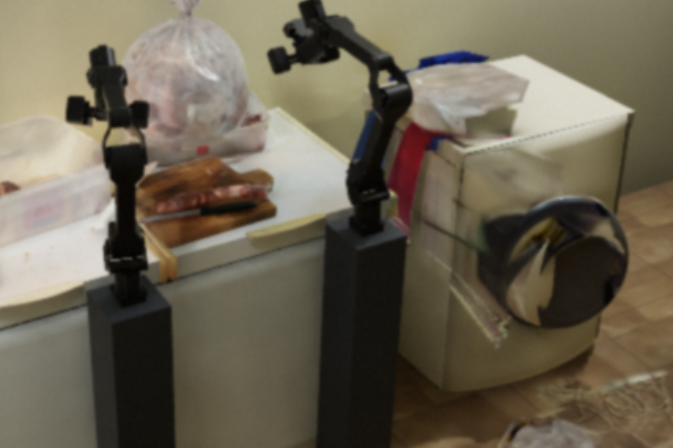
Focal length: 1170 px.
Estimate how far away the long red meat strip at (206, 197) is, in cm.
289.8
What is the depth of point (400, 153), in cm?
326.4
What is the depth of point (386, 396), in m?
2.99
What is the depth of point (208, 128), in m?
3.00
